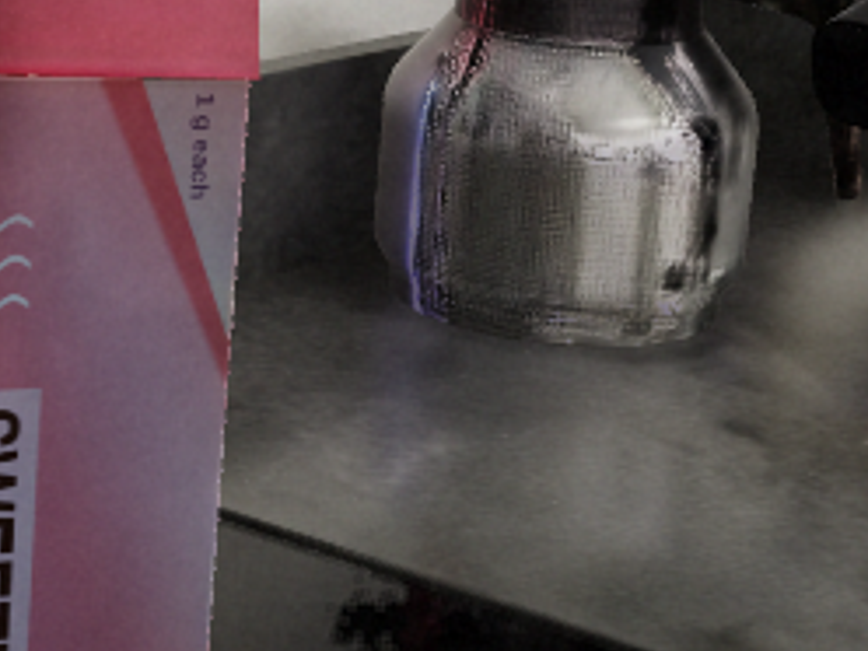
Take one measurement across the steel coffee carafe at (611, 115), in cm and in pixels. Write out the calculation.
True span: about 15.2 cm
Endpoints: (385, 101), (759, 125)
Span in pixels = sqrt((759 - 385)^2 + (125 - 101)^2) = 375 px
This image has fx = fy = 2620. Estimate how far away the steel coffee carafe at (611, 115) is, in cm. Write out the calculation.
Distance = focal length * true span / span in pixels = 2620 * 15.2 / 375 = 106.2 cm
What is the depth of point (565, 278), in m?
1.042
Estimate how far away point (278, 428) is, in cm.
93.7
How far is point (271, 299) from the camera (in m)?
1.100
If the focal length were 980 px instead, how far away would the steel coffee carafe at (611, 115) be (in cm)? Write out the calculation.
Distance = focal length * true span / span in pixels = 980 * 15.2 / 375 = 39.7 cm
